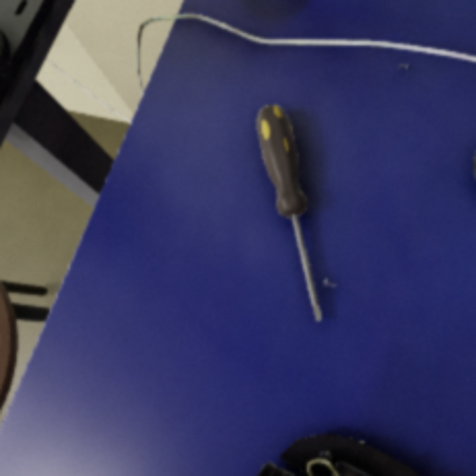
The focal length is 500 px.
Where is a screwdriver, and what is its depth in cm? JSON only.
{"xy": [283, 161], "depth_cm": 31.6}
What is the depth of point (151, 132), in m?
0.36
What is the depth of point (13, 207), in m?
1.22
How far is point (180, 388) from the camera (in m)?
0.30
